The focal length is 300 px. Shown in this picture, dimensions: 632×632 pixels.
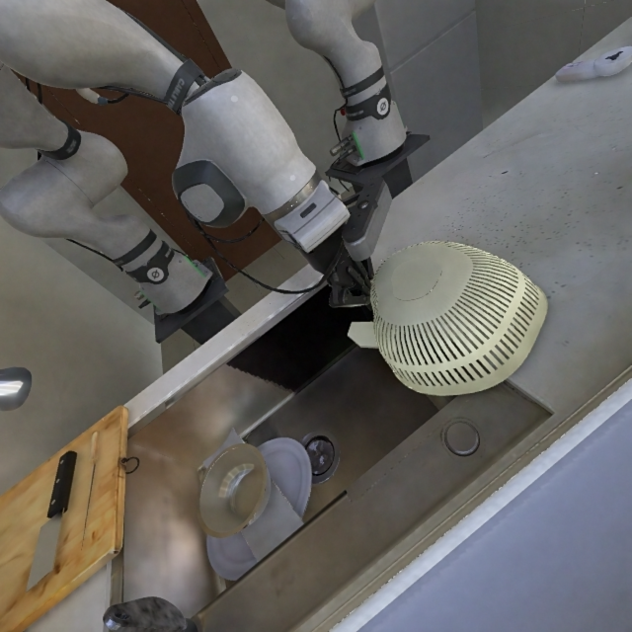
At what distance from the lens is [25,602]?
1.435ft

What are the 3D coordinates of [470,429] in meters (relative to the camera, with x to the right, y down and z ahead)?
(0.179, 0.131, 0.348)

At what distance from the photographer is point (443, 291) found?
1.168 ft

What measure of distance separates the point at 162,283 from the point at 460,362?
684 millimetres

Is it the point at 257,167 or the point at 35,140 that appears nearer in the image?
the point at 257,167

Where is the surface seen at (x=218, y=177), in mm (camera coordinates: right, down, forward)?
(-108, -154, 333)

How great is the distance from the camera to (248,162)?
31.2 cm

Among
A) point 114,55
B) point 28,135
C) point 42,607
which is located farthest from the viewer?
point 28,135

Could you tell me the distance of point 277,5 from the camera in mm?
736

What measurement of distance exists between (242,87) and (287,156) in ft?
0.234

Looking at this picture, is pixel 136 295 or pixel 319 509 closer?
pixel 319 509

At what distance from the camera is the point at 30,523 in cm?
53.8

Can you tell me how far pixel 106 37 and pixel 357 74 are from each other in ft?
1.871

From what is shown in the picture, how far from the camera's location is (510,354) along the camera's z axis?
35.0cm

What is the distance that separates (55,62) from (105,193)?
14.71 inches

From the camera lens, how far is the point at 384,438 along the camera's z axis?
59.7 cm

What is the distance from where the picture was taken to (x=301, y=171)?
33.5 cm
